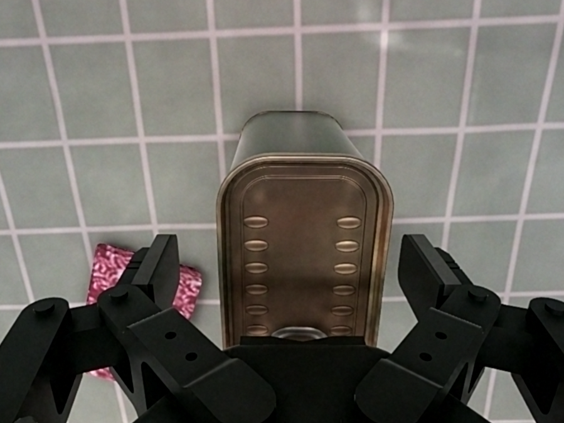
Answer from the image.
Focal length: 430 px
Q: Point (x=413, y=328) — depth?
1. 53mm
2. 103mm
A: 2. 103mm
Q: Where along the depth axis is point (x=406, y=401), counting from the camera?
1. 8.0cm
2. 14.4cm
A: 1. 8.0cm
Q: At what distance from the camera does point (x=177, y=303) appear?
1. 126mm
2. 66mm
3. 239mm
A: 3. 239mm
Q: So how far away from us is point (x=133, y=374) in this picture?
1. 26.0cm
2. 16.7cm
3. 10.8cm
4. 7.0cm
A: 3. 10.8cm
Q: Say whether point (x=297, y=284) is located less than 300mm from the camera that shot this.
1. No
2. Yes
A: 2. Yes
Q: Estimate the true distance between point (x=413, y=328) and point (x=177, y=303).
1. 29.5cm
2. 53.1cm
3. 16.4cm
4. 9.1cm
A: 3. 16.4cm
